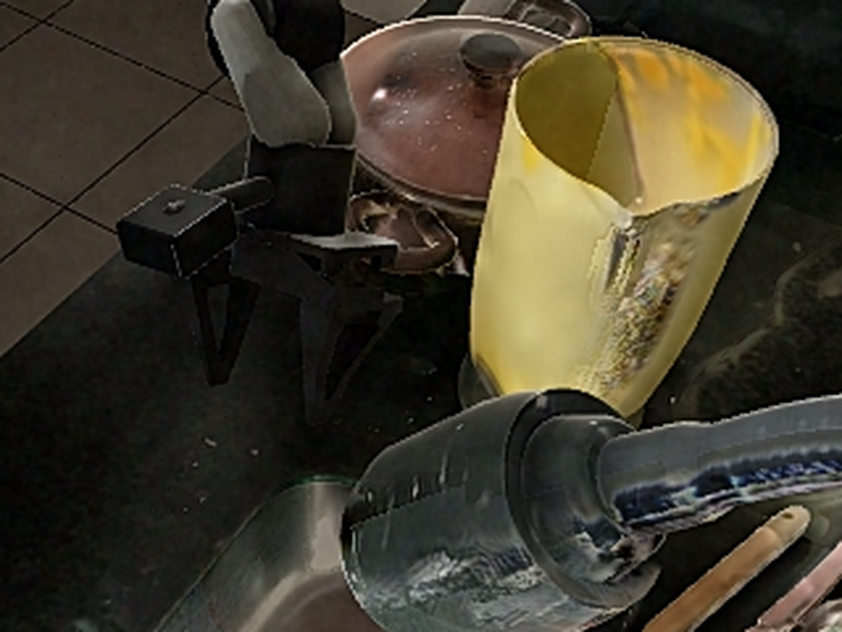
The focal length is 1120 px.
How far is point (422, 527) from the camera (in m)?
0.209
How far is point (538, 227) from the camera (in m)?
0.568
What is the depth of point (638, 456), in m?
0.188
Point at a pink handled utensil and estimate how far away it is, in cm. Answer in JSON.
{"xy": [774, 620], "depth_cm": 62.5}
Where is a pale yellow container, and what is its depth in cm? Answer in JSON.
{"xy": [609, 185], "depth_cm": 68.2}
